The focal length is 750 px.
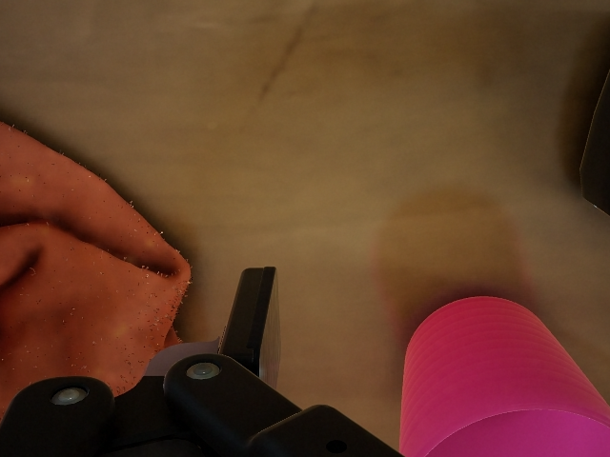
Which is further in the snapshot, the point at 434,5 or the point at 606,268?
the point at 606,268

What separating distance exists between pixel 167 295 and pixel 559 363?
0.132m

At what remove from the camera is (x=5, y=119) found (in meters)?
0.269

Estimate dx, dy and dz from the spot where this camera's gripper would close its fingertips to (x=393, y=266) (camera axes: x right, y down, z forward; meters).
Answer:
(-0.004, 0.002, 0.119)

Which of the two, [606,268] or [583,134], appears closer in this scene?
[583,134]

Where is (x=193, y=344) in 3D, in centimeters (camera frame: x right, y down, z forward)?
(-1.9, 2.0, 12.9)

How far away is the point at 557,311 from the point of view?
29.2 centimetres

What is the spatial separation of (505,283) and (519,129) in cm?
6.1

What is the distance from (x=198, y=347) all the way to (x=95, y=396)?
25mm

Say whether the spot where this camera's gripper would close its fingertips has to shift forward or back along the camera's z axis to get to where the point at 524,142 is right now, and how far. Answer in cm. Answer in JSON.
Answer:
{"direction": "forward", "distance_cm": 9.8}

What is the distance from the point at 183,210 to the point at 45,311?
0.197 feet

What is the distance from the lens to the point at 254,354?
121mm

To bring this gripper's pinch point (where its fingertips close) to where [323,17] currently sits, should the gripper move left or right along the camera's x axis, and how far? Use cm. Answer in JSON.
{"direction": "left", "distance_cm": 3.2}

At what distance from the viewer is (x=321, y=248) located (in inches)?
11.21

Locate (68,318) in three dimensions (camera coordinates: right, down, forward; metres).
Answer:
(-0.081, 0.031, 0.257)

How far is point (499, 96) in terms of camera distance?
25.9 centimetres

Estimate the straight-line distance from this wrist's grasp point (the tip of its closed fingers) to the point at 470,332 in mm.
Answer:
92

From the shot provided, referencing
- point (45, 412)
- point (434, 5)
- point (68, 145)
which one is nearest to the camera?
point (45, 412)

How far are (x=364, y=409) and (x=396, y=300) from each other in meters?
0.053

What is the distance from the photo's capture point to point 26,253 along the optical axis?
0.865 ft

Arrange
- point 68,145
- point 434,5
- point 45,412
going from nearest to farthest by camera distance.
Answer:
point 45,412, point 434,5, point 68,145

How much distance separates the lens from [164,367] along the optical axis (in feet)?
0.402

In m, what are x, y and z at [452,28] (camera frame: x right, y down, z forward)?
(0.049, -0.067, 0.251)

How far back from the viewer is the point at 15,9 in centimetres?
25.3

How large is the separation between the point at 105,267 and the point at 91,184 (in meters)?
0.031

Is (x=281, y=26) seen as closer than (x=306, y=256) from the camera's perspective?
Yes

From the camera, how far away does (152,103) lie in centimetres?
26.4
